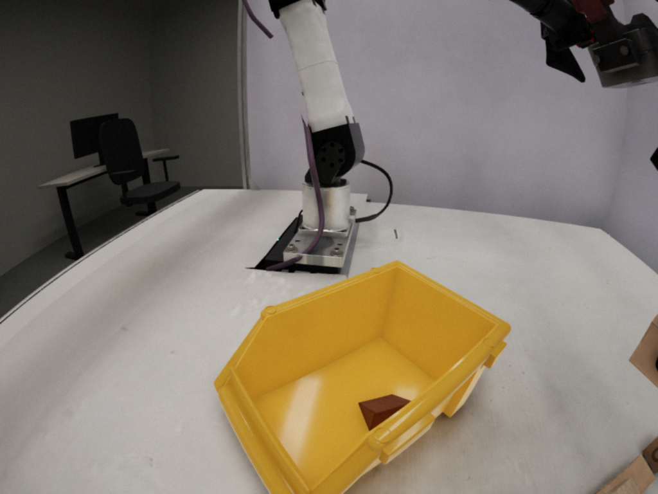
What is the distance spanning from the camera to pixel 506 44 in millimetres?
486

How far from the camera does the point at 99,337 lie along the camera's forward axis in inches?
9.60

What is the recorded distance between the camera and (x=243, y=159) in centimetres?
75.0

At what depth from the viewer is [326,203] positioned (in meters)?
0.405

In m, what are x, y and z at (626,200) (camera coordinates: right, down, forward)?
(0.811, -0.127, 0.483)

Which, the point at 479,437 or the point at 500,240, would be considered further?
the point at 500,240

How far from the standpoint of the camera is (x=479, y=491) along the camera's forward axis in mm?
126

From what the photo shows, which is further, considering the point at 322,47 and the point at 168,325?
the point at 322,47

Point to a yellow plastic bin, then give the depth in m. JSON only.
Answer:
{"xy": [397, 343], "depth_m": 0.253}

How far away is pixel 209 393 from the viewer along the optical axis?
8.08 inches

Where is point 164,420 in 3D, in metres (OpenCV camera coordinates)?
(-0.129, 0.136, 0.175)

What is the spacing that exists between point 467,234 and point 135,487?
0.589 meters

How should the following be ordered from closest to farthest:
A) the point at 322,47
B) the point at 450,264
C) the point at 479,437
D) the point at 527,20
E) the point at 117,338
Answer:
the point at 479,437 → the point at 117,338 → the point at 322,47 → the point at 450,264 → the point at 527,20

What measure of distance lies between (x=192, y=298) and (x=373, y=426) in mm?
256

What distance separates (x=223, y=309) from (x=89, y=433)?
199 mm

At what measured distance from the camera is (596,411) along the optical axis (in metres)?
0.153

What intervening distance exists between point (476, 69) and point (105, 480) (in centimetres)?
88.6

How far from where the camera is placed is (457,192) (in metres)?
0.683
